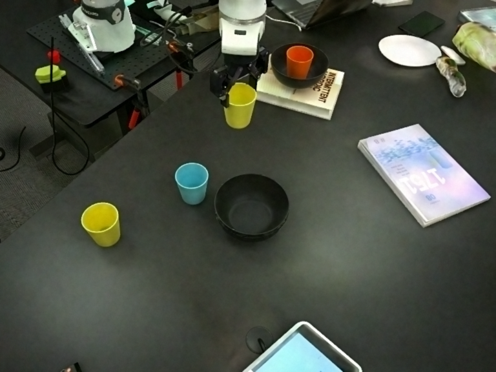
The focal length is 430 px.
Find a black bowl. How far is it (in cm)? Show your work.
Position in the image: (261, 206)
Endpoints: (214, 205), (289, 205)
Size in the image = 289 − 214 = 75 px
True size ≈ 17.3 cm
Depth = focal length × true size ÷ size in the image = 430 × 17.3 ÷ 75 = 99.2 cm
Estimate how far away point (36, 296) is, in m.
0.902
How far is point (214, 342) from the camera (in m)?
0.861
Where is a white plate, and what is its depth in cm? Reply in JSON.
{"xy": [401, 51], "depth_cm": 149.0}
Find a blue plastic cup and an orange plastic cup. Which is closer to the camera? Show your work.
Blue plastic cup: pixel (191, 193), depth ≈ 100.7 cm
Orange plastic cup: pixel (295, 57), depth ≈ 128.7 cm
Comparison: 100.7 < 128.7
Closer: blue plastic cup
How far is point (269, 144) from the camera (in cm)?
119.9
